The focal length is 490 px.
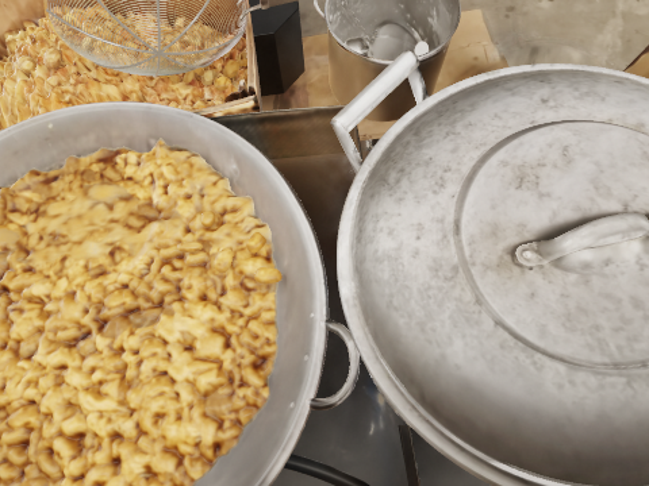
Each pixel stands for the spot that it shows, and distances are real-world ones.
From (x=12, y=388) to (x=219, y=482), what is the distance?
29.6cm

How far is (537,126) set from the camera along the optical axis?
1.474 ft

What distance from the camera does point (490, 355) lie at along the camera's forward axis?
39.1 cm

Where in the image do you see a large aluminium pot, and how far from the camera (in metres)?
(402,408), 0.422 metres

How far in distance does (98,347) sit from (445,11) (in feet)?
3.37

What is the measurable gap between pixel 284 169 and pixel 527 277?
523mm

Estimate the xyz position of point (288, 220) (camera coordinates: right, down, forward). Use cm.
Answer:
(-4.8, -3.0, 64.4)

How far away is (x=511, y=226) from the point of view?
41.7cm

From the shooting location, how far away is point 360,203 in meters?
0.48

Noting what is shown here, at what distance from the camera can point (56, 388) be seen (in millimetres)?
610

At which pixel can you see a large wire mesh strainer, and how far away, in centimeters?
[99,60], 69.8 centimeters

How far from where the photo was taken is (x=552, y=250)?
1.310 feet

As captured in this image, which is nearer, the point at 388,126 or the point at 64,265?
the point at 64,265

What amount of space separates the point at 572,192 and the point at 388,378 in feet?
0.73

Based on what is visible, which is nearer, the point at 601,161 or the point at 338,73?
the point at 601,161

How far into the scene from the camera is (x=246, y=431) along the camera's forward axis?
59.4 centimetres

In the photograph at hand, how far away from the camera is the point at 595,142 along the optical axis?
43.6 cm

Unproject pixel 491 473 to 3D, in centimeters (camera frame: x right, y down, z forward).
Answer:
(13.3, 18.5, 40.1)

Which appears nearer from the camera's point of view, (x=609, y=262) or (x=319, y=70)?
(x=609, y=262)
